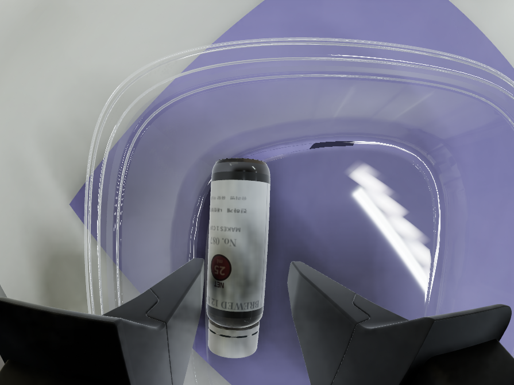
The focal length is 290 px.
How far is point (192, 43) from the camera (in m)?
0.137
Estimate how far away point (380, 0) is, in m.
0.113
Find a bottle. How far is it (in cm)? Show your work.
Location: (244, 177)
Endpoints: (234, 328), (241, 158)
Apparent span = √((241 - 234)² + (328 - 158)²) = 170 px
Physical span ≈ 6.5 cm
Distance = focal length · physical span / apparent span = 290 · 6.5 / 170 = 11.1 cm
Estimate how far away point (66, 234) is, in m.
0.152
